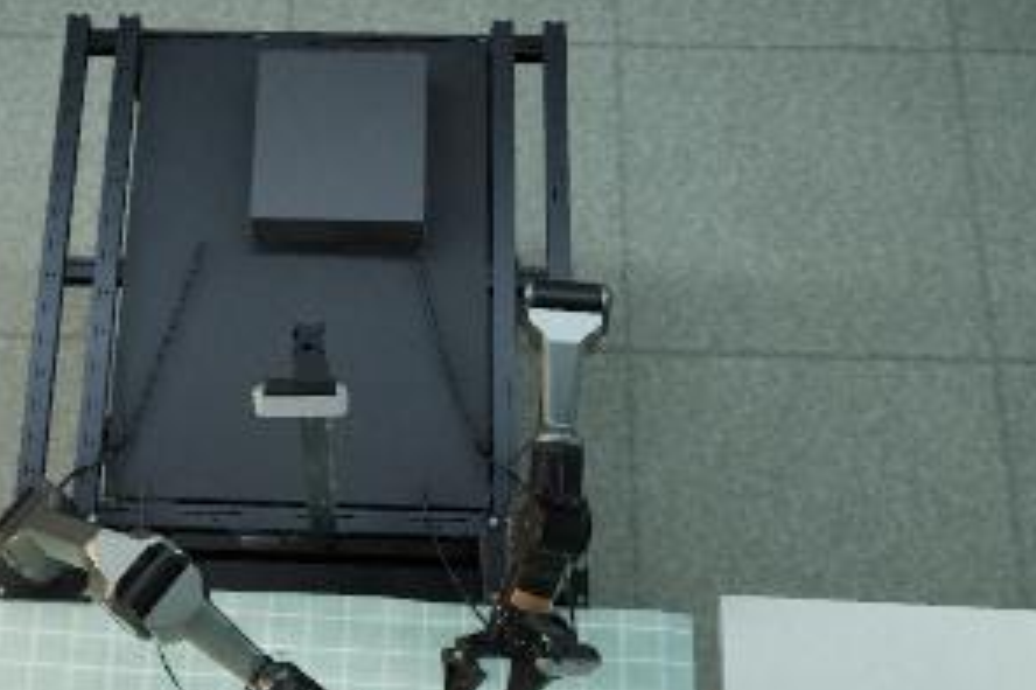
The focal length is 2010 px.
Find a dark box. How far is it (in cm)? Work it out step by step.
Position in the image: (330, 113)
Edge pixels: (337, 49), (337, 241)
Apparent size = 241 - 49 = 192 px
Physical size ≈ 27.1 cm
Distance = focal length · physical size / apparent size = 2010 · 27.1 / 192 = 283.7 cm
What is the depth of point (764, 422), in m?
3.29
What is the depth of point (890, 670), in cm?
236.6
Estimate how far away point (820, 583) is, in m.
3.17
